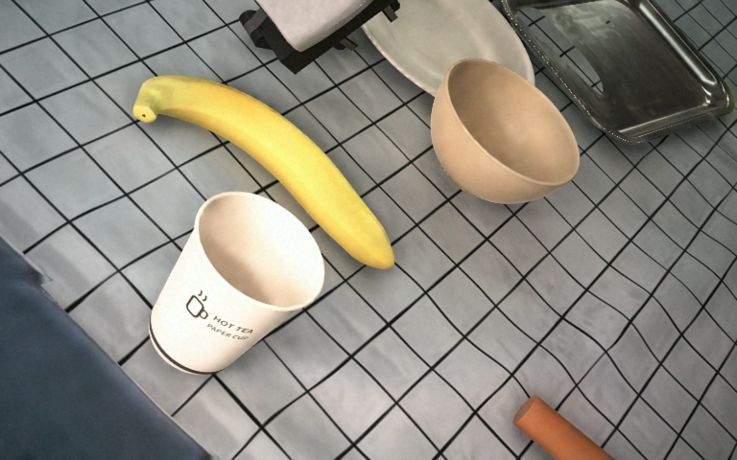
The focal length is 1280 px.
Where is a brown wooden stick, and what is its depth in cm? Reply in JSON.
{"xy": [562, 431], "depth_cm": 78.9}
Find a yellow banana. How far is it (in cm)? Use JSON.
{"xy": [255, 126], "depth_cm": 80.5}
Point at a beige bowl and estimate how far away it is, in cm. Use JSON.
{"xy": [472, 113], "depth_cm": 96.9}
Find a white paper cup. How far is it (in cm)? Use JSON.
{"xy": [231, 310], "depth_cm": 63.5}
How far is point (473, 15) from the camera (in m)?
1.085
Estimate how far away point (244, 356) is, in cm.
71.0
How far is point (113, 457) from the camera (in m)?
0.626
